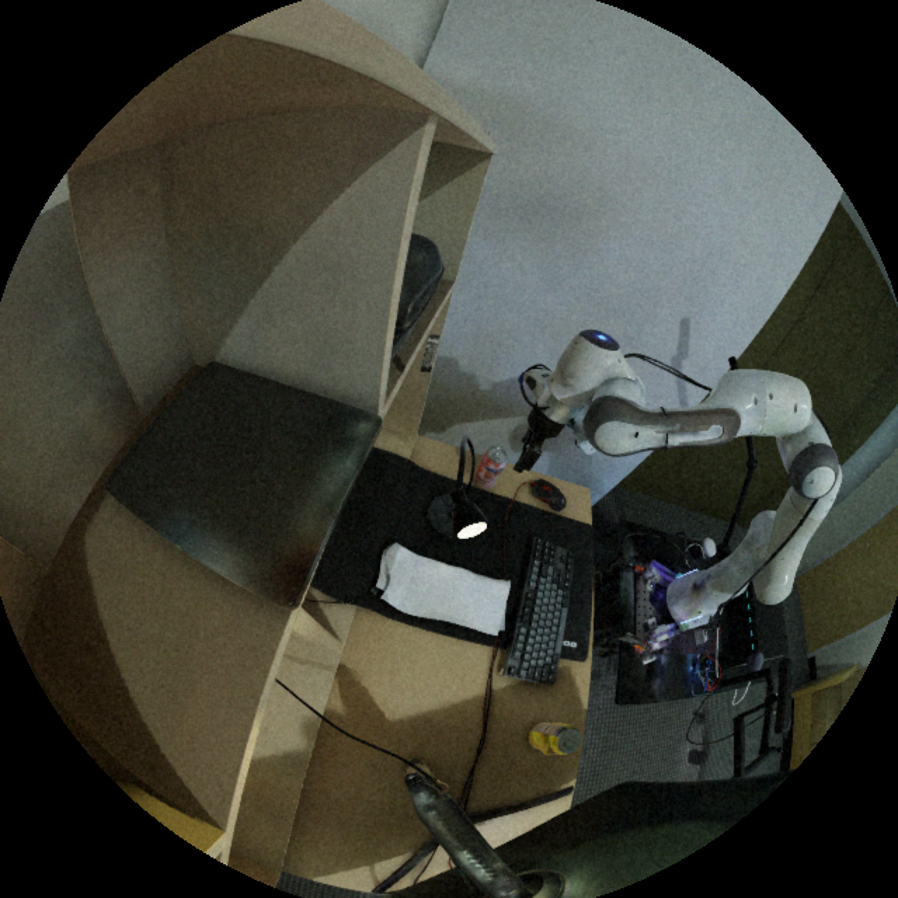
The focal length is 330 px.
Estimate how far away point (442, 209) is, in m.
0.459
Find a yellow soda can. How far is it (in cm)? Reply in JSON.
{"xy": [543, 734], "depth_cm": 45.9}
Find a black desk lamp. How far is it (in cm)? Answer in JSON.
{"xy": [466, 518], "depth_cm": 27.4}
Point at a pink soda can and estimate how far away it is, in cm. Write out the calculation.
Location: (494, 460)
Edges: (480, 488), (500, 447)
Apparent span = √((500 − 480)² + (488 − 447)²) = 46 px
Physical span ≈ 12.3 cm
Depth = focal length × physical span / apparent span = 330 × 12.3 / 46 = 88.2 cm
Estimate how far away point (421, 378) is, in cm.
75.6
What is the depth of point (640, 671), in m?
0.647
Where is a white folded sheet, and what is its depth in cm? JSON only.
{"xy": [428, 584], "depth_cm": 67.2}
